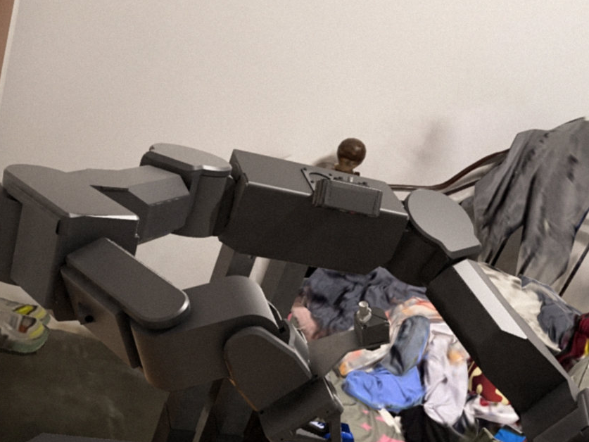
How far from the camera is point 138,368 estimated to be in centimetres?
70.5

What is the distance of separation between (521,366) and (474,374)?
0.831 m

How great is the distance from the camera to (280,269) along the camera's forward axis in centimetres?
141.3

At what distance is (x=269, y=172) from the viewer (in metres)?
1.210

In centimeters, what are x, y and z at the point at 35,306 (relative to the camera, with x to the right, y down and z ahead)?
(-81.0, 26.7, 256.7)

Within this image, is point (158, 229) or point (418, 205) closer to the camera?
point (158, 229)

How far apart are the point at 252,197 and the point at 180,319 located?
1.753 feet

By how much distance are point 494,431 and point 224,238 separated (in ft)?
3.610

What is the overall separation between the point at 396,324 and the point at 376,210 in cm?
96.9

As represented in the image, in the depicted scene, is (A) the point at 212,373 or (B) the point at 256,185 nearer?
(A) the point at 212,373

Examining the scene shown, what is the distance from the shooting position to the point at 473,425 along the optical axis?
1.974m

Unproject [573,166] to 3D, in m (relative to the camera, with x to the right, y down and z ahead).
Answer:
(0.757, -0.147, 2.326)

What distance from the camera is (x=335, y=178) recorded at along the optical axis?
1.150 metres

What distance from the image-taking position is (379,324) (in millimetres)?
714

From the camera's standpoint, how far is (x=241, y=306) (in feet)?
2.162

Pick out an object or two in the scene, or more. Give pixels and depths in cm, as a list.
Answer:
- grey draped cloth [555, 170]: 232.5 cm

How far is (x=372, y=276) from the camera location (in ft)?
7.012

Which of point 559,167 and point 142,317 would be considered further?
point 559,167
